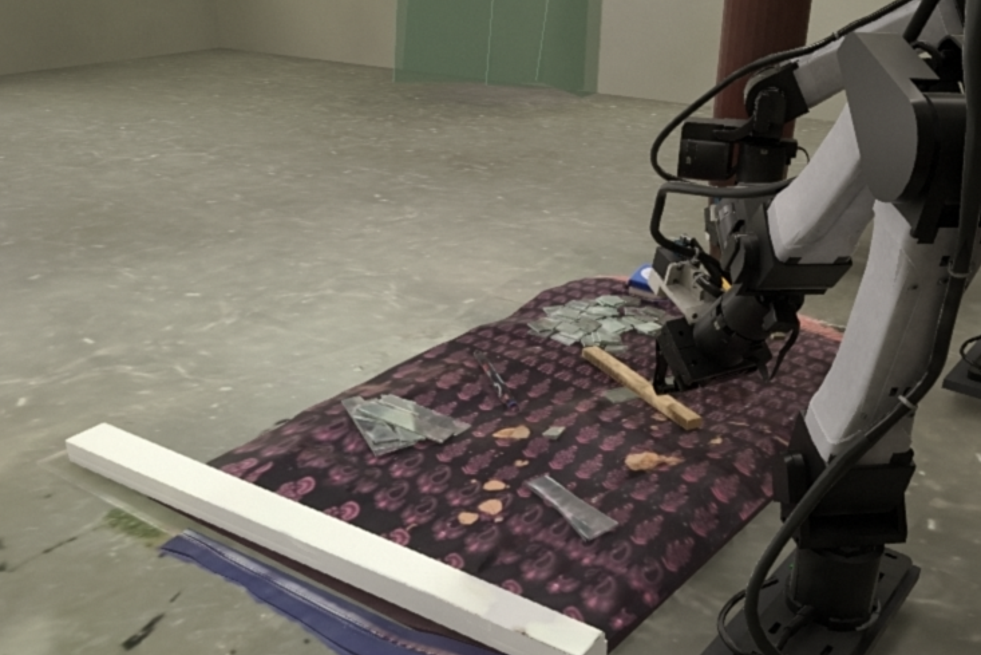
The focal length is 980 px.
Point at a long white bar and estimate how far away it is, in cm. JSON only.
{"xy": [131, 458], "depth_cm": 93.4}
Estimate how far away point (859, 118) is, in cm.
58.5
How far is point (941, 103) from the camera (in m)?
0.532
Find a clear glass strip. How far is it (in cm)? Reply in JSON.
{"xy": [582, 515], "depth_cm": 88.6}
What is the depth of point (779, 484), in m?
0.718
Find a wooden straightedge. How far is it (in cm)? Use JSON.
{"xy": [610, 363], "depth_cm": 116.2}
